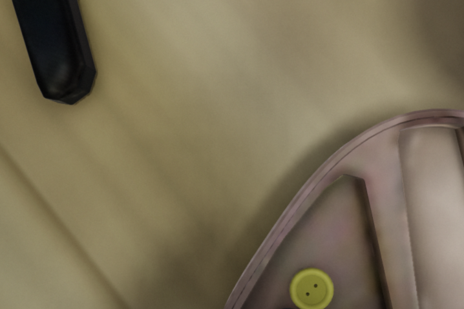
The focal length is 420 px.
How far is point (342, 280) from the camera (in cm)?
10.9
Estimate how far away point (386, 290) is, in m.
0.103
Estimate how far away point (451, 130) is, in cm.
10.9
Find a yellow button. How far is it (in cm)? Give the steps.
Pixel: (320, 291)
Opposite edges: (296, 273), (327, 305)
Span in pixels = sqrt((327 - 296)^2 + (305 - 273)^2) = 45 px
Actual span ≈ 1.1 cm
Distance = focal length * actual span / span in pixels = 420 * 1.1 / 45 = 10.3 cm
